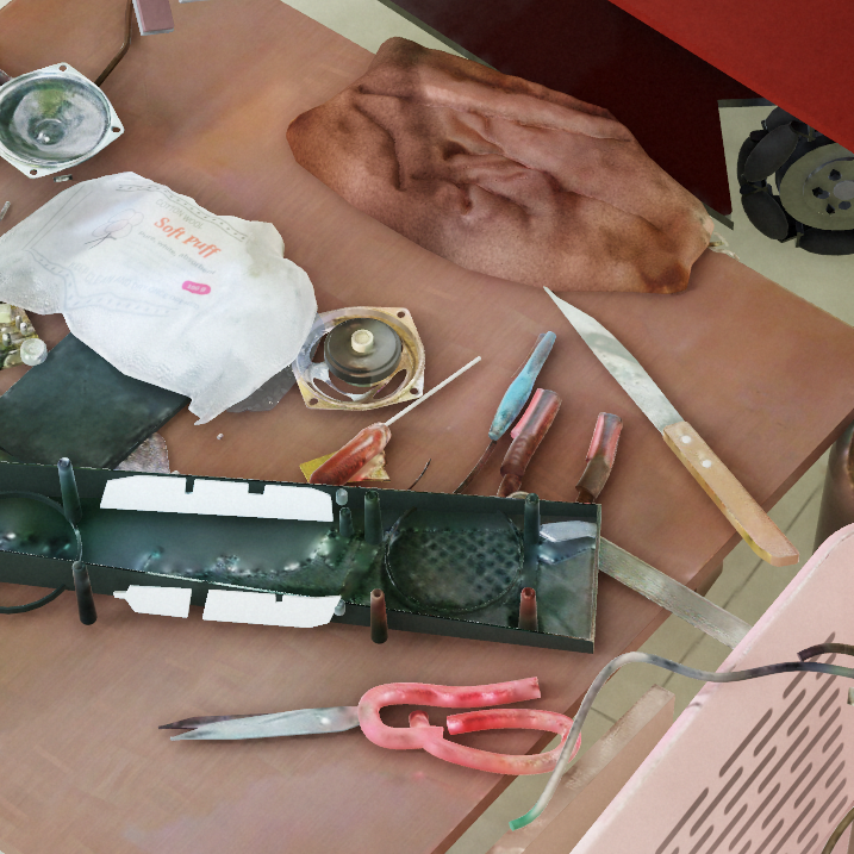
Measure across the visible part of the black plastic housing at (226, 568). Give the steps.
Actual size ≈ 9.0 cm
Endpoints: (223, 621), (232, 477)
Apparent size = √((232 - 223)² + (621 - 477)²) = 144 px
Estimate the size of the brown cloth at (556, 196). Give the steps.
Actual size ≈ 27.2 cm
Endpoints: (314, 107), (703, 250)
Apparent size = √((703 - 314)² + (250 - 107)²) = 414 px
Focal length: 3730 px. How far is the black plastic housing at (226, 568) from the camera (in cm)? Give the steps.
Depth = focal length · actual size / apparent size = 3730 · 9.0 / 144 = 233.1 cm
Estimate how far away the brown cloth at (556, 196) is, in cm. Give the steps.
Depth = focal length · actual size / apparent size = 3730 · 27.2 / 414 = 245.1 cm
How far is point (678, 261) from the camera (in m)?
2.353
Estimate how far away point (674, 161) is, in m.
2.450
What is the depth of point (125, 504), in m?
2.231
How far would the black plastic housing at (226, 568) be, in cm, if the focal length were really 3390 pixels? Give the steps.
Depth = focal length · actual size / apparent size = 3390 · 9.0 / 144 = 211.9 cm
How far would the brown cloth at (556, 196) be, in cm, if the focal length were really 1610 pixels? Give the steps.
Depth = focal length · actual size / apparent size = 1610 · 27.2 / 414 = 105.8 cm
